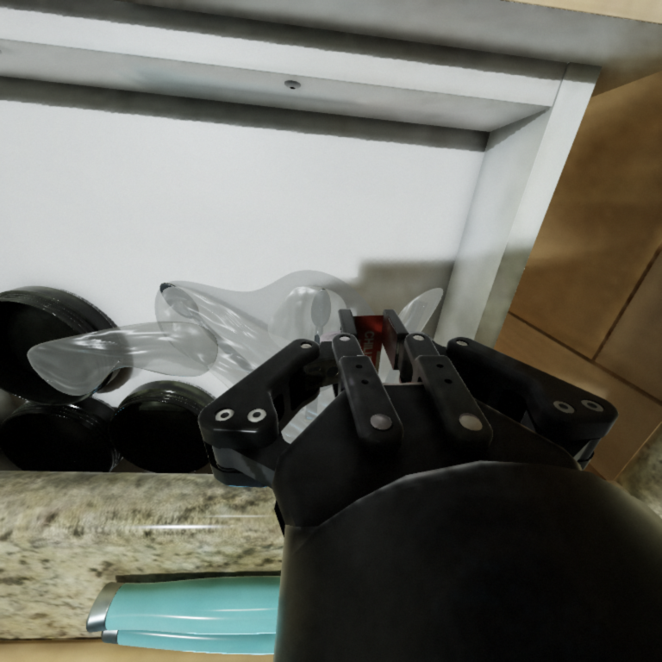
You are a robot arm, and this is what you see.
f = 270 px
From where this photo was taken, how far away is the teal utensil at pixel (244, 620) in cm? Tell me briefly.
About 14 cm.
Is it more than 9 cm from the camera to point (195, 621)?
Yes
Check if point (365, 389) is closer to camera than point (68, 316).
Yes
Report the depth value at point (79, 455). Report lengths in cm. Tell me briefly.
I'd estimate 28 cm.
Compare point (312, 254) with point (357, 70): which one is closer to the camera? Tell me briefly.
Looks like point (357, 70).
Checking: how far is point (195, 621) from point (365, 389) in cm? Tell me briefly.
Around 17 cm, point to point.
